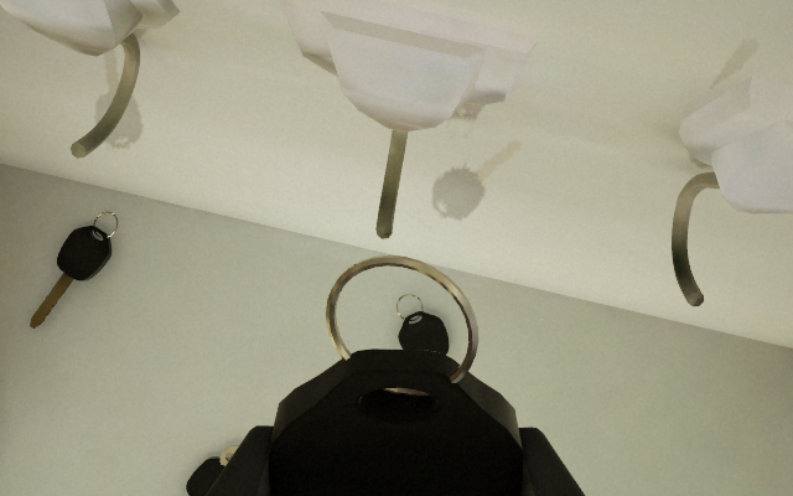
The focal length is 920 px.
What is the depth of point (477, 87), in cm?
10.1
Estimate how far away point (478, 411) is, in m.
0.115
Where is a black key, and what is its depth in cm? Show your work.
Location: (429, 329)
Edge pixels: (402, 325), (443, 323)
Size in the image = sqrt((443 - 402)**2 + (325 - 323)**2) = 41 px
Physical size ~ 2.8 cm
Distance from the camera = focal length * physical size / size in the image = 920 * 2.8 / 41 = 62.8 cm
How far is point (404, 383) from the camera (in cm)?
11.4
